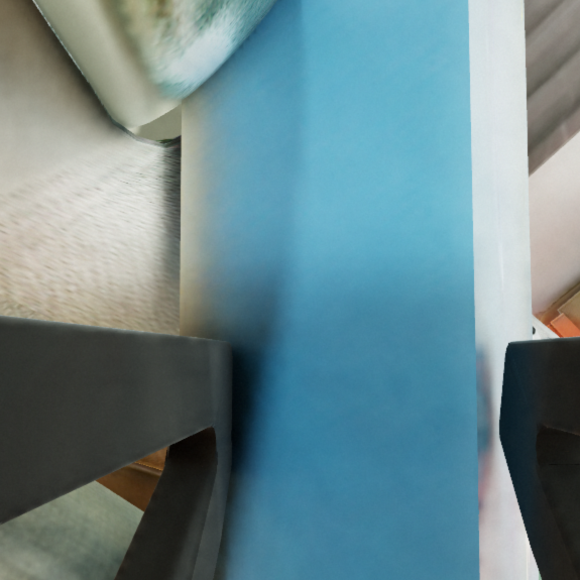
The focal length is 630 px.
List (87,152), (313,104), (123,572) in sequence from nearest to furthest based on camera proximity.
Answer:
(123,572) → (313,104) → (87,152)

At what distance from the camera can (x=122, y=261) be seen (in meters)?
0.118

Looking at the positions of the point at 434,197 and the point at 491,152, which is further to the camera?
the point at 491,152

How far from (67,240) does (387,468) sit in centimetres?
6.9

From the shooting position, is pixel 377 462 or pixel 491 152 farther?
pixel 491 152

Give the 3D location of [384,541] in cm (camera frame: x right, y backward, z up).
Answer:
(1.2, -7.5, -3.1)

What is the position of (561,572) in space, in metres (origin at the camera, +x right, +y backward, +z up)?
(0.029, -0.065, -0.030)

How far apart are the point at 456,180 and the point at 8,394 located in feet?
0.191

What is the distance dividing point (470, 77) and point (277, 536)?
63 millimetres

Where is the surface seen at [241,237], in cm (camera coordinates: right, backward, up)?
(-0.7, -8.7, 0.7)

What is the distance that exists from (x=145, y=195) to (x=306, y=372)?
5.1 centimetres

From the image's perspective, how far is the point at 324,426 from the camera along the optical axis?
7.9 centimetres

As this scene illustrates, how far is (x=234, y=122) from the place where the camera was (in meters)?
0.089

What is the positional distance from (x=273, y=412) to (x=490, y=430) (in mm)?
30

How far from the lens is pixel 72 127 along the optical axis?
0.103 meters

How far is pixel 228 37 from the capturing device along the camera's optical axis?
0.075 metres

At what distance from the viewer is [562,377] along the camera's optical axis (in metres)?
0.064

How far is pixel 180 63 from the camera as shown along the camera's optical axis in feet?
0.219

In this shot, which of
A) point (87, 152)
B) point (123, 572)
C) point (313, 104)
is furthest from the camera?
point (87, 152)

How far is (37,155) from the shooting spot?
0.102 m

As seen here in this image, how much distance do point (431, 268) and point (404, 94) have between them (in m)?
0.022

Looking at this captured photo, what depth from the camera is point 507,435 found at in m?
0.083
